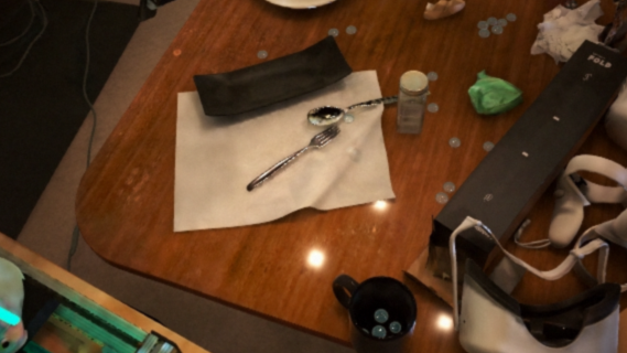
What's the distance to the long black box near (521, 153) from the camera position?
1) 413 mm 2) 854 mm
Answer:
2
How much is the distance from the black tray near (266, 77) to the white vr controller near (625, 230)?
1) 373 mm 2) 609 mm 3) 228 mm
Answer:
2
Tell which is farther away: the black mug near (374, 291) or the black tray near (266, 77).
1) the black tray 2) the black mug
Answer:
1
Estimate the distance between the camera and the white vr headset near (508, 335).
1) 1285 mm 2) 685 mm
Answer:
2
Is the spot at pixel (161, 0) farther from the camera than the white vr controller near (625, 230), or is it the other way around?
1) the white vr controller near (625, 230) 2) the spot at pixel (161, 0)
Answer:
1
